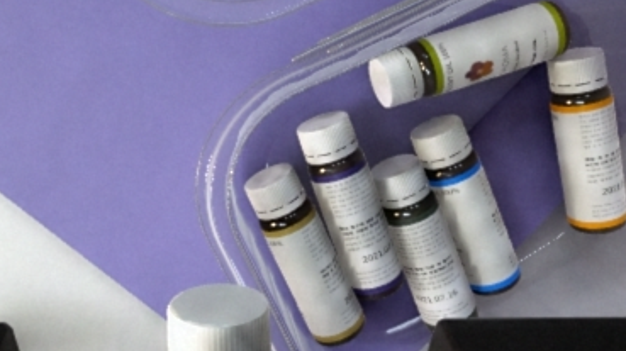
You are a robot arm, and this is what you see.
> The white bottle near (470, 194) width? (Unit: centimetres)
around 2.1 cm
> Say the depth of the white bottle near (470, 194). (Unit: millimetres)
around 291 mm
